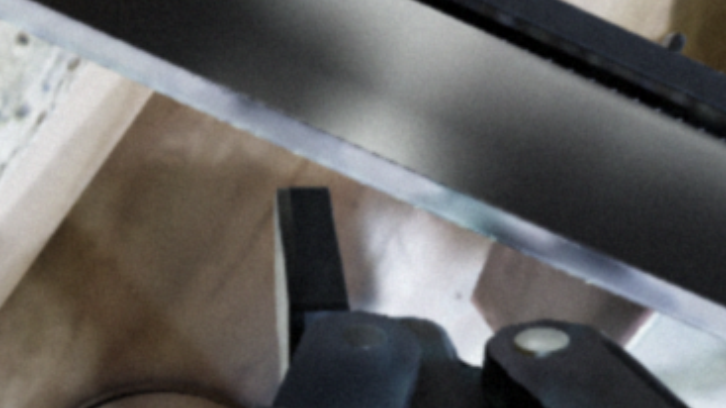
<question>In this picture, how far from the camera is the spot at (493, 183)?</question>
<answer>The depth is 21.7 centimeters.</answer>
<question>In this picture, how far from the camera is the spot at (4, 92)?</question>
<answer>The depth is 49.6 centimeters.</answer>
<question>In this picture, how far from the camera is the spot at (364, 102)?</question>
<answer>The depth is 21.5 centimeters.</answer>
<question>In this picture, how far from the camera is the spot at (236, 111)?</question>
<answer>The depth is 21.3 centimeters.</answer>
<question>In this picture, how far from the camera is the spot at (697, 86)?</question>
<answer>The depth is 21.8 centimeters.</answer>
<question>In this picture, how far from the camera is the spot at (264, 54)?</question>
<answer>The depth is 21.3 centimeters.</answer>
